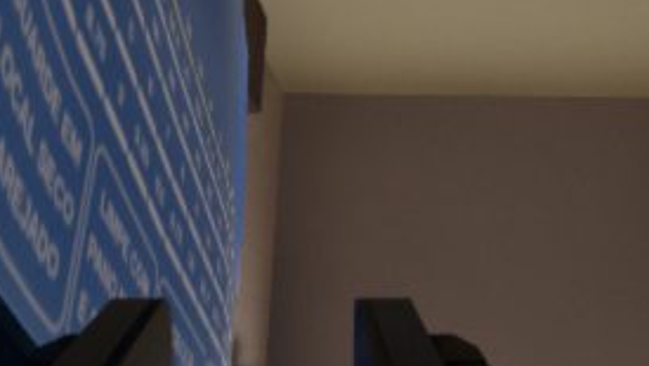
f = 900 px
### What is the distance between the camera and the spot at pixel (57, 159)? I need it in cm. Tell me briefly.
Depth: 18 cm.

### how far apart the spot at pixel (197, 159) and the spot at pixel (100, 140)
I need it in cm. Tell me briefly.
Estimated: 12 cm.

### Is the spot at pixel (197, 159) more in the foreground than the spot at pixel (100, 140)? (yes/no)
No.

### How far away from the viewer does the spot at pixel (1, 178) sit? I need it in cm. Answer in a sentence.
That's 15 cm.

